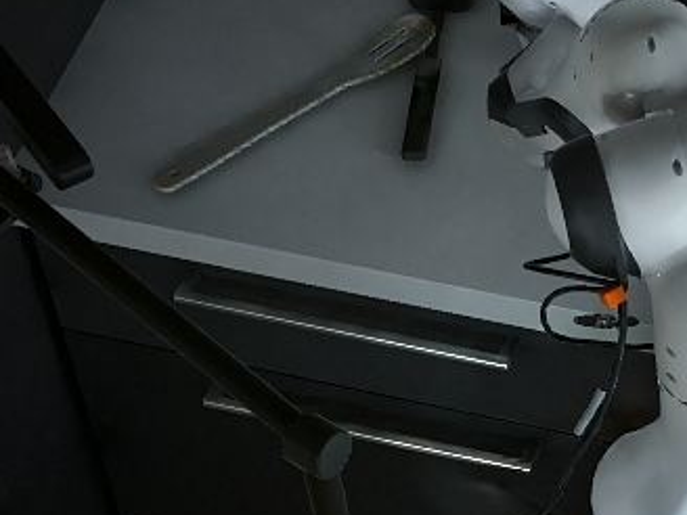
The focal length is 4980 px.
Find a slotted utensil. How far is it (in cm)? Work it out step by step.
Pixel: (394, 36)
Endpoints: (162, 192), (431, 21)
Apparent span = √((431 − 162)² + (192 − 21)²) = 319 px
Physical span ≈ 30.7 cm
Depth = focal length × physical span / apparent span = 4980 × 30.7 / 319 = 479.3 cm
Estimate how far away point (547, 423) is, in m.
4.647
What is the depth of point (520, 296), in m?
4.488
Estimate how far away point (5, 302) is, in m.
4.704
